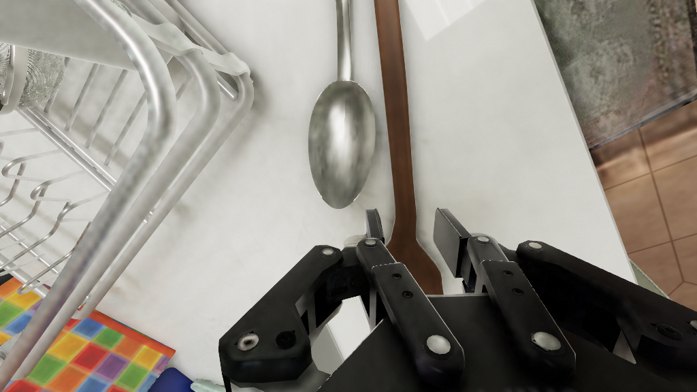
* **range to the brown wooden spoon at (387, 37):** 17 centimetres
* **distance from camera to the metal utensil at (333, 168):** 21 centimetres
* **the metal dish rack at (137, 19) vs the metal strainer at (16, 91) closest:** the metal dish rack
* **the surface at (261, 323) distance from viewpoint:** 8 centimetres
